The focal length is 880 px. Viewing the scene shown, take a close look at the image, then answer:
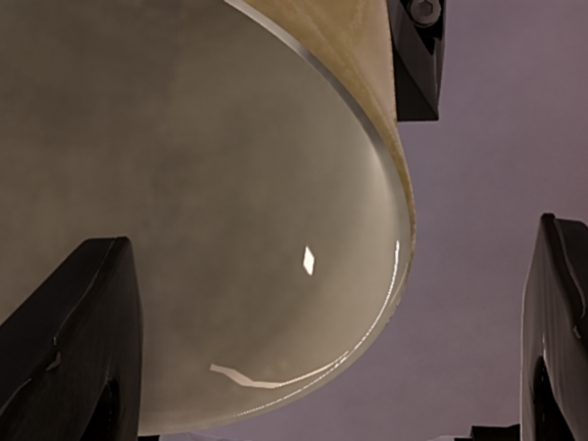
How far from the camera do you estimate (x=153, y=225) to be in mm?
151

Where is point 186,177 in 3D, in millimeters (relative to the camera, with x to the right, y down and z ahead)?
(-19, -8, 157)

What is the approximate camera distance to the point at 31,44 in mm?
165

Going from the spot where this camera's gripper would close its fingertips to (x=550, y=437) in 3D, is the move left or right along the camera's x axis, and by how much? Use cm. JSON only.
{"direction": "right", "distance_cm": 2.4}

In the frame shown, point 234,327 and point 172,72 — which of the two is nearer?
point 234,327

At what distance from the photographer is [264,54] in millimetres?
169

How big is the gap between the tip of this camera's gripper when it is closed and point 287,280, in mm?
33

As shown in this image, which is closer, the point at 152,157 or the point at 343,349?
the point at 343,349

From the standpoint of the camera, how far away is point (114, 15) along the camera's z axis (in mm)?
180

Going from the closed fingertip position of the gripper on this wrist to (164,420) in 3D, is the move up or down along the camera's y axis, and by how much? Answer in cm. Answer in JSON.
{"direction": "down", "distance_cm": 2.2}

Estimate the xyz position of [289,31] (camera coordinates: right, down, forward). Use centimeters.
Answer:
(0.0, -1.6, 7.6)

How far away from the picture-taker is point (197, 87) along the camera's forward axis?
6.73 inches

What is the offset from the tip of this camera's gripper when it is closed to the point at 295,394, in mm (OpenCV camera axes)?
(-1, 16, 23)

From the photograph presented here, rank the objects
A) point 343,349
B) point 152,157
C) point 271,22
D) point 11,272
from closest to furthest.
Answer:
point 271,22
point 343,349
point 11,272
point 152,157

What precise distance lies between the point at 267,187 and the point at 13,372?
0.081 metres

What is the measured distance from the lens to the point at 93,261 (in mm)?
87

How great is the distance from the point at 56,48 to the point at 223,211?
4.9 centimetres

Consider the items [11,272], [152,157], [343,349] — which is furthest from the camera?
[152,157]

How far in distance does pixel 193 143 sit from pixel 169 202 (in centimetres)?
1.4

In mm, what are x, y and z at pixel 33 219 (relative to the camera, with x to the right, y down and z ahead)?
(-43, 0, 147)

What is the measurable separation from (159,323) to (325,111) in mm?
43

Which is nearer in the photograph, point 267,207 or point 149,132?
point 267,207

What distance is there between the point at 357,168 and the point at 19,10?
0.081 m

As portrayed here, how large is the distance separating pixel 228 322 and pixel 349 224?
27 mm

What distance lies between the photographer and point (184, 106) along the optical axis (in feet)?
0.552

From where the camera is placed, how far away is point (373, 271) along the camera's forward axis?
0.107m

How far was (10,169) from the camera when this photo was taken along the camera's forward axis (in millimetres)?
150
